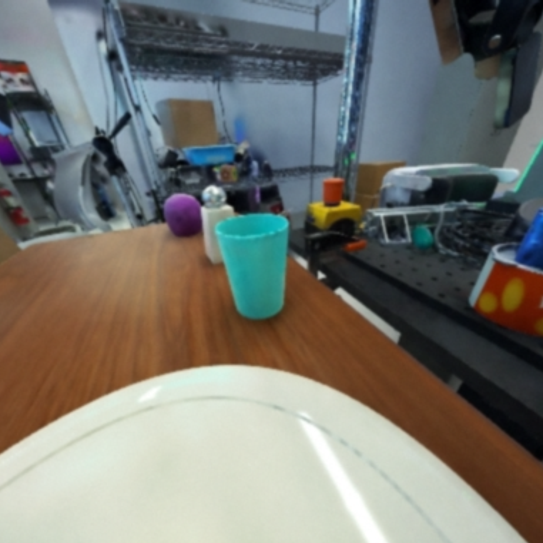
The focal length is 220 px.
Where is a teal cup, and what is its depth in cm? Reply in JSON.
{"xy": [255, 287], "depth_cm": 14.5}
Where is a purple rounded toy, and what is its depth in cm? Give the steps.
Location: (180, 223)
Endpoints: (183, 193), (183, 236)
Size in pixels = 236 - 193 = 43 px
True size ~ 6.1 cm
Depth = focal length * true size / size in pixels = 220 * 6.1 / 43 = 31.2 cm
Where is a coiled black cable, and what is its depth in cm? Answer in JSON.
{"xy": [483, 235], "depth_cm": 27.4}
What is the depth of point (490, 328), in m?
0.19
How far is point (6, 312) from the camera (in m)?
0.19
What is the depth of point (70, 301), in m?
0.20
